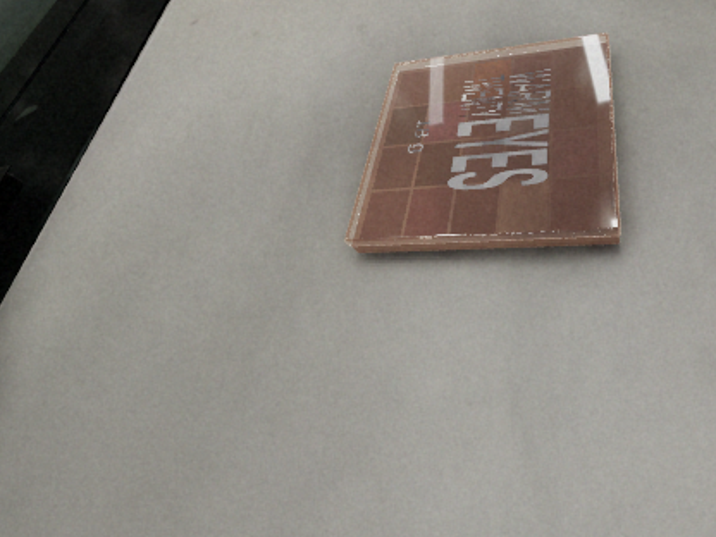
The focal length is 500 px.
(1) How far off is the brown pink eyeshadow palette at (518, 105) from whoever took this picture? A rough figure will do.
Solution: 8 inches
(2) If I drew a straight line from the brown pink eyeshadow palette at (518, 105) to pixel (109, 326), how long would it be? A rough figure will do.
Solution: 8 inches
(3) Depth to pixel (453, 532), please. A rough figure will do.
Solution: 6 inches
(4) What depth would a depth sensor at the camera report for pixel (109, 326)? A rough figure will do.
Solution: 10 inches
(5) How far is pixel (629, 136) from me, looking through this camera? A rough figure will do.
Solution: 7 inches
